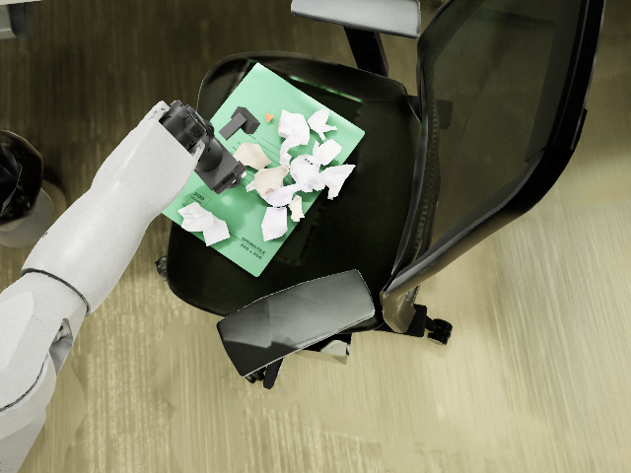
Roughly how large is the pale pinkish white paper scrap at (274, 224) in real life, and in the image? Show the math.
Real span ≈ 5.7 cm
Edges: (274, 208), (274, 238)
Span in pixels = 238 − 208 = 30 px
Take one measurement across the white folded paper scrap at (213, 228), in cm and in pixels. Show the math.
Real span ≈ 4.4 cm
Edges: (203, 232), (226, 225)
Span in pixels = √((226 − 203)² + (232 − 225)²) = 24 px
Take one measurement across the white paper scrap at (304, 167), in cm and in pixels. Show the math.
Real span ≈ 7.4 cm
Edges: (302, 154), (310, 191)
Span in pixels = √((310 − 302)² + (191 − 154)²) = 38 px
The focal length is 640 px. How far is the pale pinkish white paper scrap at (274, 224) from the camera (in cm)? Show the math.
Depth = focal length × real span ÷ span in pixels = 640 × 5.7 ÷ 30 = 121.6 cm
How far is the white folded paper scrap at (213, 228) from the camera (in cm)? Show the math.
Depth = focal length × real span ÷ span in pixels = 640 × 4.4 ÷ 24 = 117.3 cm
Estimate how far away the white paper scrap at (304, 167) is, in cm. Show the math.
Depth = focal length × real span ÷ span in pixels = 640 × 7.4 ÷ 38 = 124.6 cm
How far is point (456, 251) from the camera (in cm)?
75.7
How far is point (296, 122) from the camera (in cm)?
120.4
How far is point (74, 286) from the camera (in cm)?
74.2
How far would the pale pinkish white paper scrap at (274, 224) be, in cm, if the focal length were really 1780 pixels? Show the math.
Depth = focal length × real span ÷ span in pixels = 1780 × 5.7 ÷ 30 = 338.2 cm
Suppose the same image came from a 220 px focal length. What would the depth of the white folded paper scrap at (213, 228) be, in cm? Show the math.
Depth = focal length × real span ÷ span in pixels = 220 × 4.4 ÷ 24 = 40.3 cm
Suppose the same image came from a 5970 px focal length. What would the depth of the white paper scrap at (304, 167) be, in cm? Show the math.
Depth = focal length × real span ÷ span in pixels = 5970 × 7.4 ÷ 38 = 1162.6 cm
